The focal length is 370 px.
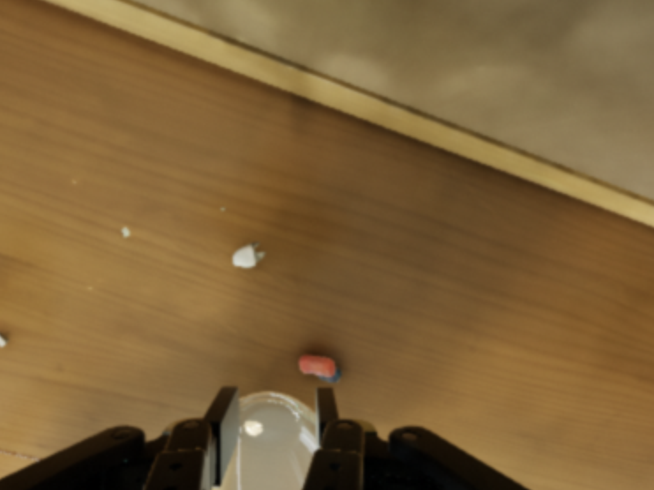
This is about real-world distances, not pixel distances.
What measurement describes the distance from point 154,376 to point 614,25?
275 mm

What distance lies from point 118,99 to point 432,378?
0.27m

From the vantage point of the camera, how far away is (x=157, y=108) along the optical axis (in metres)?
0.20

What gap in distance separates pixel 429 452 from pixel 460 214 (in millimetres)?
168

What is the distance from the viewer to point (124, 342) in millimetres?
233

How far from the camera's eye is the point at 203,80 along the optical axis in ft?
0.65

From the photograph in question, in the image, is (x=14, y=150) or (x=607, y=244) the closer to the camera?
(x=14, y=150)

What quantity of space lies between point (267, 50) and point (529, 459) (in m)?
0.34

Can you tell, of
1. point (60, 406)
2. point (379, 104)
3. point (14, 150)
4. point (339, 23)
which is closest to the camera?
point (339, 23)

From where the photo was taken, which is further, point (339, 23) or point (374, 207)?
point (374, 207)

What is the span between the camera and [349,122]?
0.21 m

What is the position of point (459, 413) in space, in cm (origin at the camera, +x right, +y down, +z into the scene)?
(9.8, 12.8, 27.8)

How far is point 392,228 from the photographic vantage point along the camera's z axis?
0.766 feet

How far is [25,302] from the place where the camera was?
21.8 centimetres

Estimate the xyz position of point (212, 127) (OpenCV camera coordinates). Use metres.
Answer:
(-0.065, -0.065, 0.206)

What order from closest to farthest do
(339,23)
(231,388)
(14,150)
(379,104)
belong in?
(339,23) < (231,388) < (379,104) < (14,150)

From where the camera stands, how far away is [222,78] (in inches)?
7.88

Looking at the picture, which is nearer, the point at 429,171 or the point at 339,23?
the point at 339,23

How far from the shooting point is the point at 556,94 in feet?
0.38

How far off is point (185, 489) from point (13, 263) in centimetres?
22.1

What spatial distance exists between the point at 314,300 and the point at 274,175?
0.08 metres

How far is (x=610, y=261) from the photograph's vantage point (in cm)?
25.7

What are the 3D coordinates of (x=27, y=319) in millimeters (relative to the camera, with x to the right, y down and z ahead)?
(-196, 49, 221)
